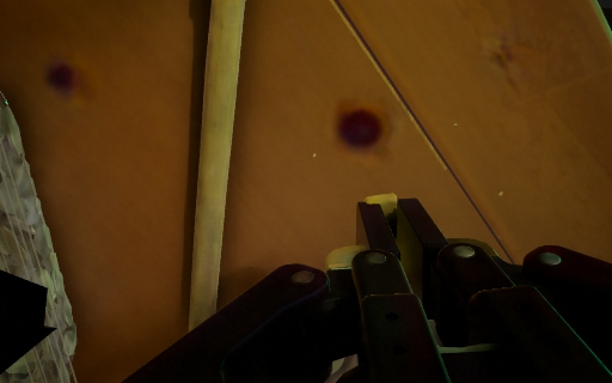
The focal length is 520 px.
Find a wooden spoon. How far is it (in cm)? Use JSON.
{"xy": [200, 302], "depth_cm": 23.6}
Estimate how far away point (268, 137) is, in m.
0.22
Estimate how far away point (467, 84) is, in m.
0.22
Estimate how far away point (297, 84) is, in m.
0.21
